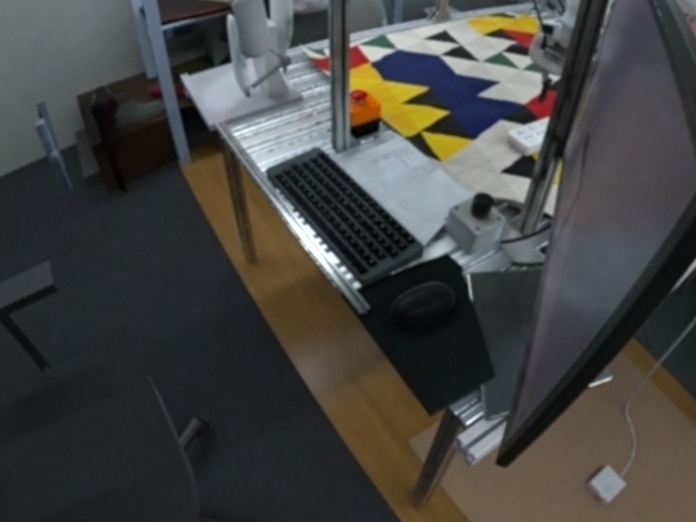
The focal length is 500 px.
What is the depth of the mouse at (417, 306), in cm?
76.9
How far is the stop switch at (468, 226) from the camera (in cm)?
87.3
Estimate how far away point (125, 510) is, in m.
0.734
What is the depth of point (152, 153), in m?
2.063
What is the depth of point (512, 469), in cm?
129.8
